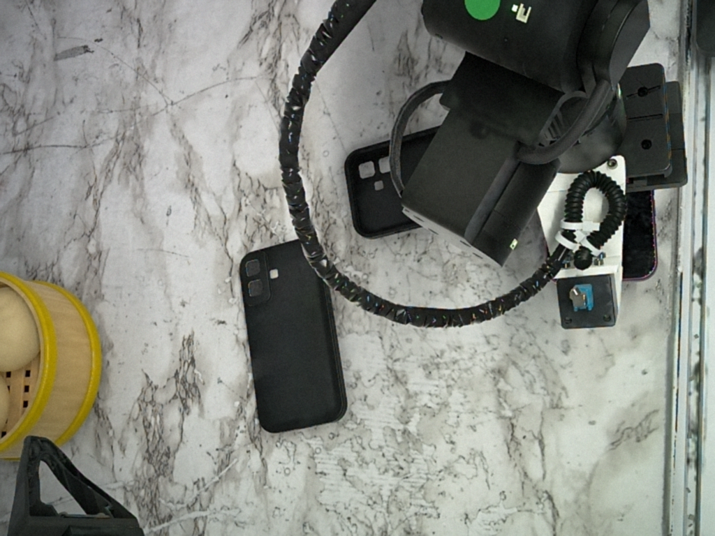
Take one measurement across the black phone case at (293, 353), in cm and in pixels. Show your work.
Real span: about 15.0 cm
Endpoints: (277, 244), (305, 428)
Apparent span = sqrt((305 - 277)^2 + (428 - 244)^2) = 186 px
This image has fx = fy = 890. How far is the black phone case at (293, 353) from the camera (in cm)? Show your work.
Distance from the camera = focal length * real span / apparent span = 890 * 15.0 / 186 = 71.8 cm
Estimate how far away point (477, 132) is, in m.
0.400
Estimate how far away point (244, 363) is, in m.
0.729
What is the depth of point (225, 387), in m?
0.732
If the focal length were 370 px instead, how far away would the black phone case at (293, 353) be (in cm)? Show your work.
Distance from the camera = focal length * real span / apparent span = 370 * 15.0 / 186 = 29.8 cm
